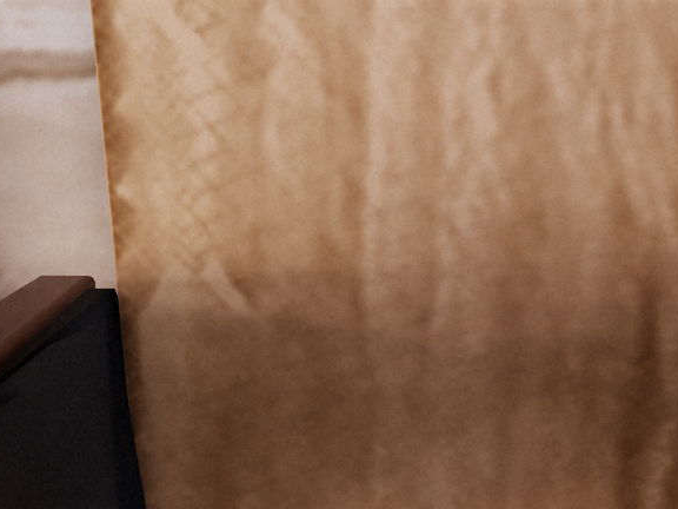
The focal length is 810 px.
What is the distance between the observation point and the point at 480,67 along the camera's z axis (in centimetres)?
5.2

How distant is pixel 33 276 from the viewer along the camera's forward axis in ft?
0.323

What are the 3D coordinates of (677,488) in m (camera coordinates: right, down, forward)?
(0.025, 0.017, 0.060)

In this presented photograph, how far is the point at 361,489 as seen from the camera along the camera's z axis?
6.2cm

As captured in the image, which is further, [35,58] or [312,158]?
[35,58]

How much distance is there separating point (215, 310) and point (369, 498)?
1.9 cm

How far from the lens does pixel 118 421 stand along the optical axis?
2.43 inches

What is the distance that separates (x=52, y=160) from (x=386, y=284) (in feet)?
0.174

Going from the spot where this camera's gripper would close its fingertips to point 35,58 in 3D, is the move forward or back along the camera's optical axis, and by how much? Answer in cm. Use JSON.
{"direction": "forward", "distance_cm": 2.7}

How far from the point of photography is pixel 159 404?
0.062m

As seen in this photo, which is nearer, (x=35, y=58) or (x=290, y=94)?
(x=290, y=94)

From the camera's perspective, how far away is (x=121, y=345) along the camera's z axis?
2.43 inches

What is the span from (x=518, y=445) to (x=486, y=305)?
11 millimetres

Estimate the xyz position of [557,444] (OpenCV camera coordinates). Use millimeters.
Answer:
(16, 14, 60)

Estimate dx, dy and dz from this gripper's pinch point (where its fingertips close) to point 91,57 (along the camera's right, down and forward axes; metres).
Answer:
(-0.034, -0.037, 0.027)

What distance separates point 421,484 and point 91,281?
30 millimetres

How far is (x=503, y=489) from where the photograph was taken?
0.201 feet

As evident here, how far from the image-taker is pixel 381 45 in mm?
53

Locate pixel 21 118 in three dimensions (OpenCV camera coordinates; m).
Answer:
(-0.036, -0.015, 0.093)

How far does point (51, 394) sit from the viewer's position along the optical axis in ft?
0.163

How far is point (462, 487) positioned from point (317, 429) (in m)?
0.012

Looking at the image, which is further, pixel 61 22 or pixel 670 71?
pixel 61 22

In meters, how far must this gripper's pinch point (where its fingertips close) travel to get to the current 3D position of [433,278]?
0.015
